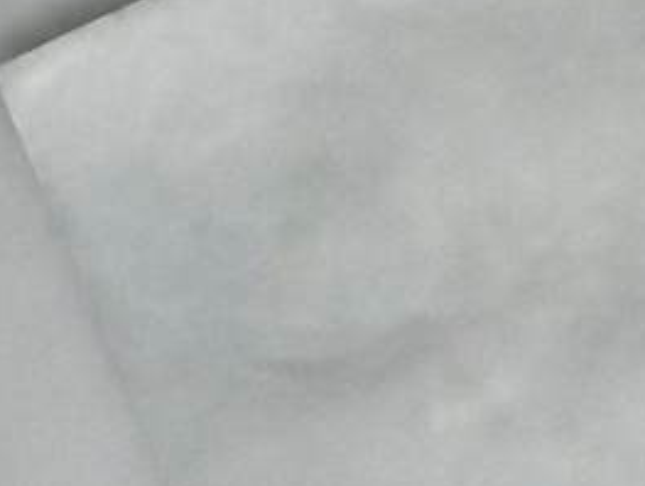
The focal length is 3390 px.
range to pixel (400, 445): 635 millimeters.
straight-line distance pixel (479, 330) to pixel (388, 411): 23 millimeters.
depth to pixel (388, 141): 657 millimeters.
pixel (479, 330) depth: 641 millimeters.
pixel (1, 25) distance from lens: 676 millimeters.
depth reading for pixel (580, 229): 647 millimeters.
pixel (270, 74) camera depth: 665 millimeters.
